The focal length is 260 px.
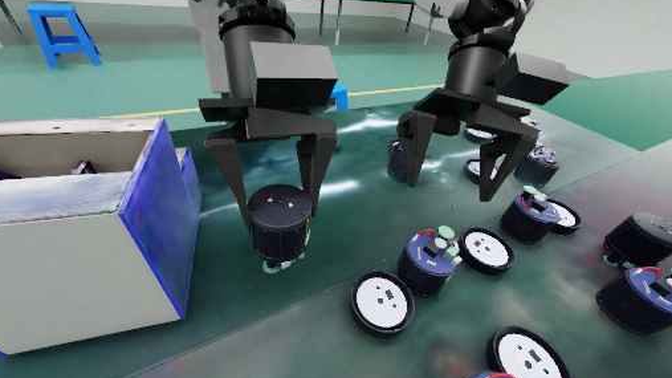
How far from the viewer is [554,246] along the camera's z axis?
0.389 metres

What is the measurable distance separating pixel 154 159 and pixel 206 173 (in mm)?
219

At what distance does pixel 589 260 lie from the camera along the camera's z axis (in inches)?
14.77

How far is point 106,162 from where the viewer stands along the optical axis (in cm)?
23.9

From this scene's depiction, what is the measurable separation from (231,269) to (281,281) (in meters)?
0.060

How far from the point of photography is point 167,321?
9.72 inches

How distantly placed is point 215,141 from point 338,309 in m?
0.208

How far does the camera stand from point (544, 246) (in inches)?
15.24

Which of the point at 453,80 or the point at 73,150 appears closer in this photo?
the point at 73,150

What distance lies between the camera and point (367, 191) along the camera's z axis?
436 mm

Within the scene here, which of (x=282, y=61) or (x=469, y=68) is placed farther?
(x=469, y=68)

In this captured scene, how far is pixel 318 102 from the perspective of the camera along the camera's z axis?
15.7cm

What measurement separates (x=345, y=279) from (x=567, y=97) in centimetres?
114.8

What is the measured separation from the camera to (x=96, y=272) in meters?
0.184

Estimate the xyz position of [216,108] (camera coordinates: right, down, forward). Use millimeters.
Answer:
(-85, -57, 186)

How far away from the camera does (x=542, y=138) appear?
0.672 meters

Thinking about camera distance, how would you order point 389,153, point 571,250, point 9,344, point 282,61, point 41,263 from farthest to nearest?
point 389,153 → point 571,250 → point 9,344 → point 41,263 → point 282,61

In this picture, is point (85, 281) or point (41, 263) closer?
point (41, 263)

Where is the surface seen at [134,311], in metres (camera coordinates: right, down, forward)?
(-0.172, 0.104, 0.223)

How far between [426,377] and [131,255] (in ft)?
0.868

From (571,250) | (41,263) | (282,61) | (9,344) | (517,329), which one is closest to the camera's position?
(282,61)

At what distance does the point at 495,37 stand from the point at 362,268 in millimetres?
284

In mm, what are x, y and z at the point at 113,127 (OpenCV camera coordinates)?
(-194, -53, 227)
